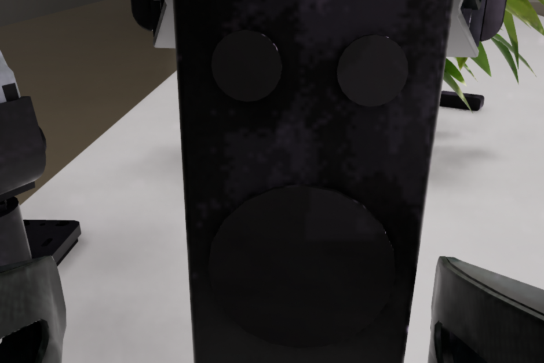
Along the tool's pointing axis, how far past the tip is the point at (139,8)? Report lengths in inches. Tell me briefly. About 3.2 inches along the axis.
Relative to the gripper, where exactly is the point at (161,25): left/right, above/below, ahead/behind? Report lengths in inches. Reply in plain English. 0.7 inches to the left, 1.6 inches up and 1.5 inches forward in the hand's frame.
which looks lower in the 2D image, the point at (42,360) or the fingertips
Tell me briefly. In the 2D image, the point at (42,360) appears lower than the fingertips.
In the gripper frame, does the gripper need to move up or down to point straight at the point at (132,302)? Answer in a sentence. For pointing at the point at (132,302), the required vertical shift in gripper coordinates is down.
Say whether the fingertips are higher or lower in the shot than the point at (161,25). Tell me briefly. In the shot, the fingertips appear lower than the point at (161,25).
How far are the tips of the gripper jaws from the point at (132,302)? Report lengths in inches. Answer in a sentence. The fingertips are 14.6 inches from the point at (132,302).
